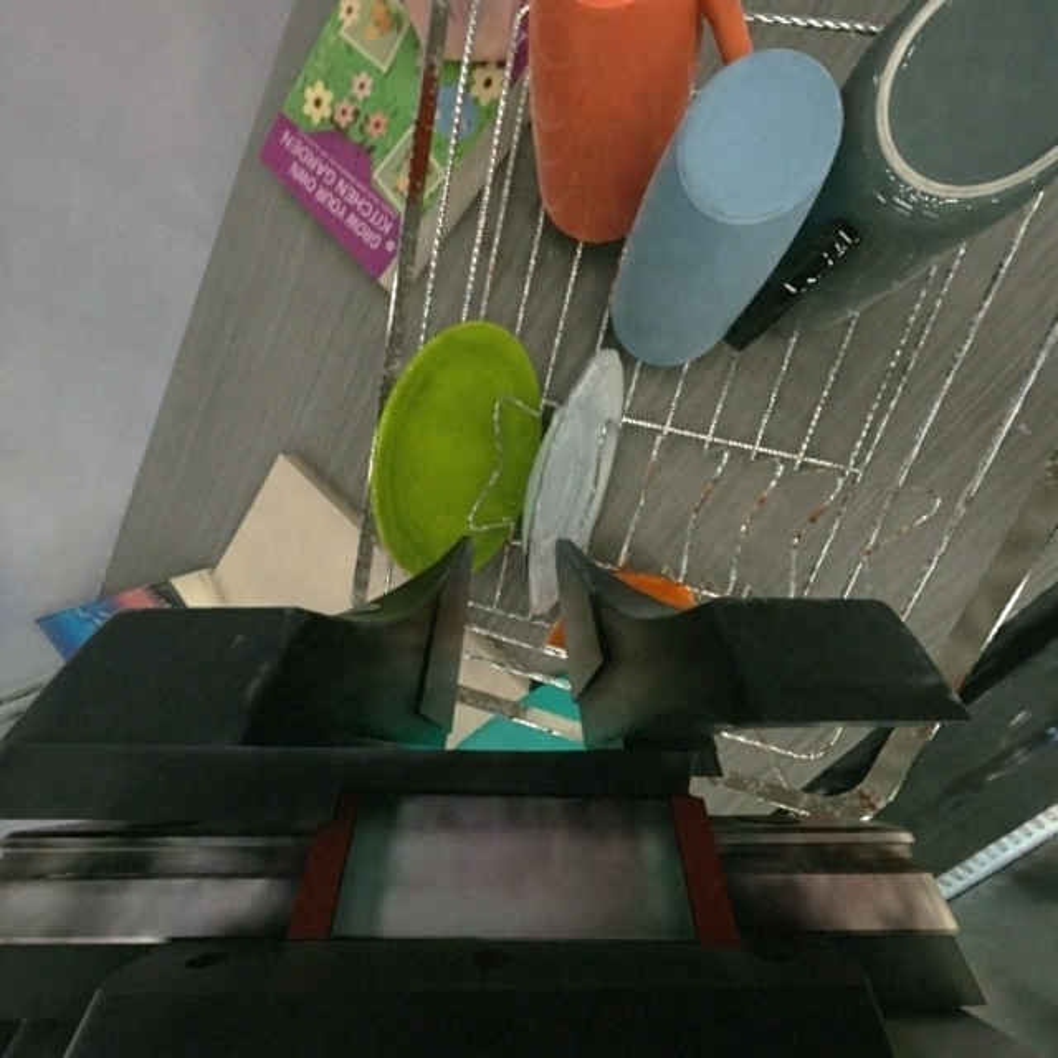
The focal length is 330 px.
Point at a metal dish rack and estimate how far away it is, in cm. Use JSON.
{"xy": [916, 349], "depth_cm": 19.9}
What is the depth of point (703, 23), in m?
0.13
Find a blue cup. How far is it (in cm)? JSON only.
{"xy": [696, 237], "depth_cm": 12.5}
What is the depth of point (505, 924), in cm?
2.2
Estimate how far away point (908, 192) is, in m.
0.12
